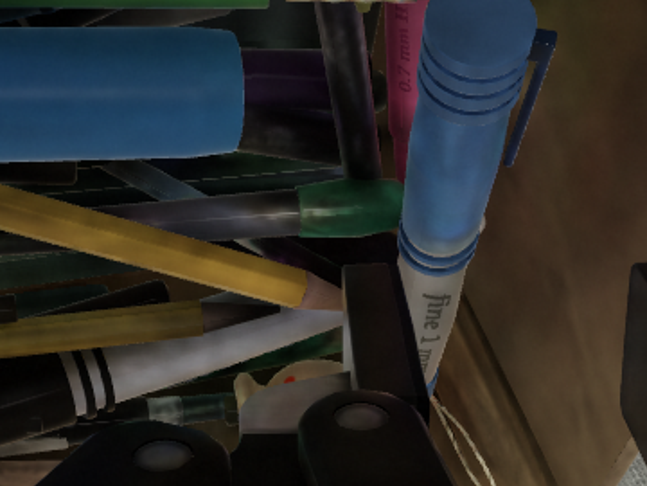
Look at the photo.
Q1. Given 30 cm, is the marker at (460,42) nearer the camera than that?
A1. yep

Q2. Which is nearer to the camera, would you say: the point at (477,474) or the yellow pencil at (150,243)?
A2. the yellow pencil at (150,243)

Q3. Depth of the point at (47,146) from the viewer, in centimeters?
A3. approx. 16.9 cm

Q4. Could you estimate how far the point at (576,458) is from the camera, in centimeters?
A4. approx. 26.0 cm

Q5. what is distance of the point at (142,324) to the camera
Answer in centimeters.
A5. approx. 25.3 cm

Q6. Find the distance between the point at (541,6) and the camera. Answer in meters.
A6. approx. 0.234 m

